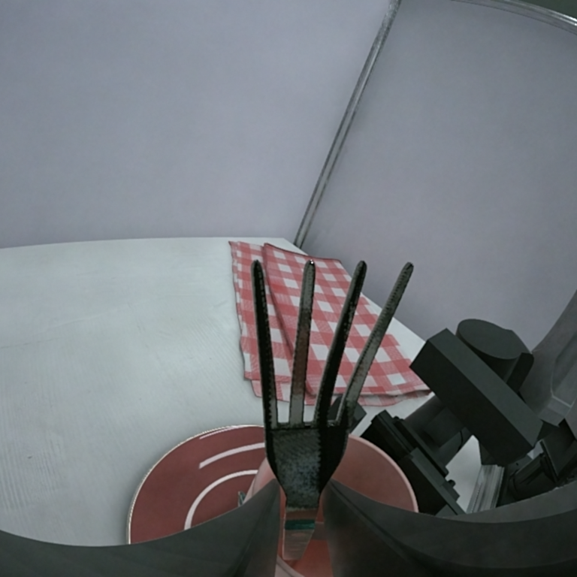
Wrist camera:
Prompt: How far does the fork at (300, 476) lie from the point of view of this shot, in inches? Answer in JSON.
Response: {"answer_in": 2.7}

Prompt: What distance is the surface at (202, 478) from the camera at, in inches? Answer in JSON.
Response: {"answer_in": 7.6}

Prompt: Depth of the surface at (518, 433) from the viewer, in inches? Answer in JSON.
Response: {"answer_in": 3.9}

